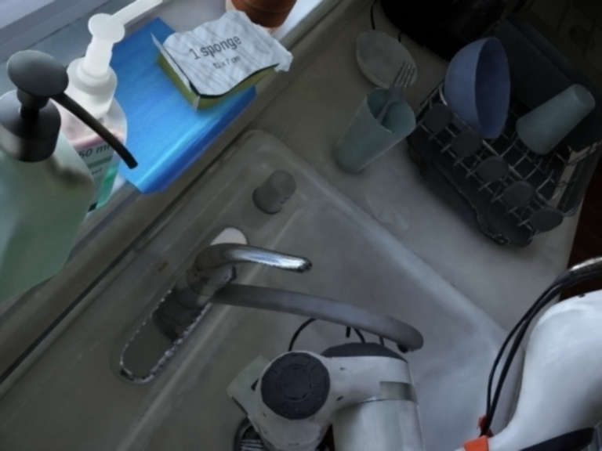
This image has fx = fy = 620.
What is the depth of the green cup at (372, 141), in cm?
96.7
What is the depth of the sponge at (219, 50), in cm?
57.9
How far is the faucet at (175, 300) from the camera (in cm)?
73.9
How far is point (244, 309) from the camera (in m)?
1.001
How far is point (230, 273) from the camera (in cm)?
66.4
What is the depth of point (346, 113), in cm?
107.8
